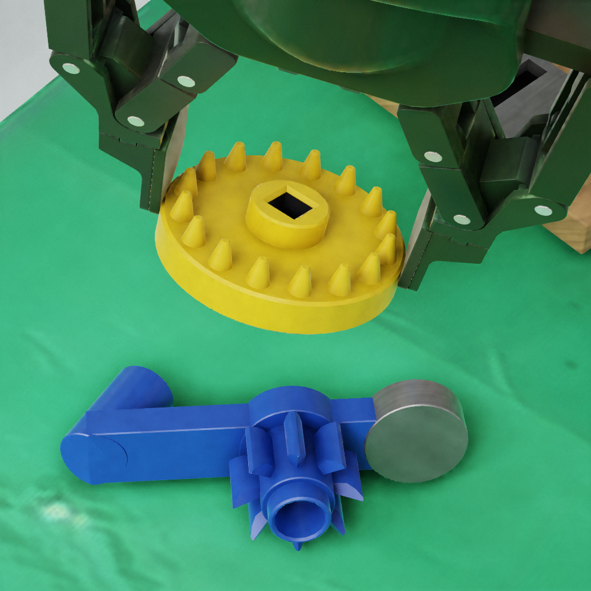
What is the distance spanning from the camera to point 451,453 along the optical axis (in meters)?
0.49

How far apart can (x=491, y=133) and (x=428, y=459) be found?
0.10 meters

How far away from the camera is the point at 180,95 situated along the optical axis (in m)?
0.41

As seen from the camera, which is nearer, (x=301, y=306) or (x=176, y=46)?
(x=176, y=46)

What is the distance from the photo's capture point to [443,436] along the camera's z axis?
0.49m

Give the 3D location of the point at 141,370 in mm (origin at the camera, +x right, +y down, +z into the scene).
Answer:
(-40, 20, 497)

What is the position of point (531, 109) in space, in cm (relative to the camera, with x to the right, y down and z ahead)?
(6.9, -5.4, 55.6)

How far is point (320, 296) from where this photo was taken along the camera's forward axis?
1.477 feet

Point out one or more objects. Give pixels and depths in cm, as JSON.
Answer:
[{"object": "wheel", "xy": [310, 243], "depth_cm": 46.4}]

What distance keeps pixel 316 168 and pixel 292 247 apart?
0.03m

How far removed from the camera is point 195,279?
1.483 feet

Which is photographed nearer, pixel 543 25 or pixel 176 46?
pixel 543 25

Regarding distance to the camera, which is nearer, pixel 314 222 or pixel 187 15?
pixel 187 15

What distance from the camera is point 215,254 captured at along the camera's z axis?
44.9 cm

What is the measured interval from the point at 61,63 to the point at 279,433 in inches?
4.57

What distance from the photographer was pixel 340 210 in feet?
1.58

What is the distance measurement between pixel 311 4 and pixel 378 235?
135mm

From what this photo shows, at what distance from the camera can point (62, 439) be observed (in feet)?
1.58
